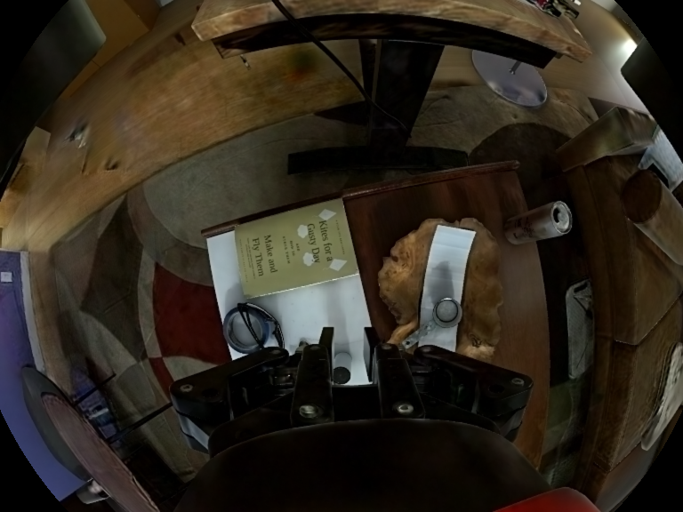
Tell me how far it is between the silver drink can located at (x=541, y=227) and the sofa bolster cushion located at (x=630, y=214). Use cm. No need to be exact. 51 centimeters
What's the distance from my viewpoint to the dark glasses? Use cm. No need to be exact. 44 centimeters
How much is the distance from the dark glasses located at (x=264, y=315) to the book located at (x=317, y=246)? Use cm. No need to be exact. 15 centimeters
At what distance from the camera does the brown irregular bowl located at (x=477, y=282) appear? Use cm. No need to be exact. 44 centimeters
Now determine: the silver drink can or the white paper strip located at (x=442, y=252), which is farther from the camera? the white paper strip
